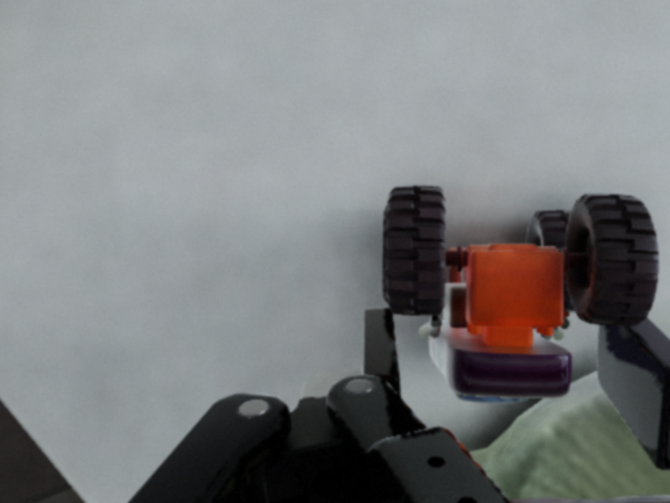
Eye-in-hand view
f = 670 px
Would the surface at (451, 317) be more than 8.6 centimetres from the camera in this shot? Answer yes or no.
yes
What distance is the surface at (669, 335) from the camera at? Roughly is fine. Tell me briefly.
I'd say 19 centimetres.
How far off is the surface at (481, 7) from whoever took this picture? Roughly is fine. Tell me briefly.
Approximately 18 centimetres.
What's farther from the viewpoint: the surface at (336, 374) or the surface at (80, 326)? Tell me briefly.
I think the surface at (80, 326).
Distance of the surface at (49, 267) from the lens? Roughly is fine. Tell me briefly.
Roughly 20 centimetres from the viewpoint.
